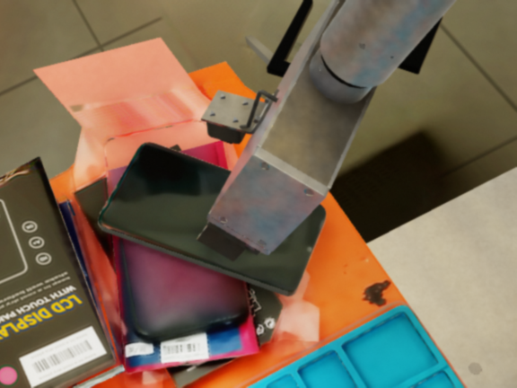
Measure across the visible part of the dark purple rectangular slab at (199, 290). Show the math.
Physical size ≈ 9.6 cm
Opposite edges: (119, 304), (249, 283)
Apparent size = √((249 - 119)² + (304 - 283)²) = 132 px
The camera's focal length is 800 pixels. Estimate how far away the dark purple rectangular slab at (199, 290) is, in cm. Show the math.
Distance = focal length · physical size / apparent size = 800 · 9.6 / 132 = 58.2 cm
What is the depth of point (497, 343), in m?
0.837
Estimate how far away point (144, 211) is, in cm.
61.0
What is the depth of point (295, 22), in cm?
118.8
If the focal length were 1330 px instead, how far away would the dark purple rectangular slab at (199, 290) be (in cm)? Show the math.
Distance = focal length · physical size / apparent size = 1330 · 9.6 / 132 = 96.7 cm
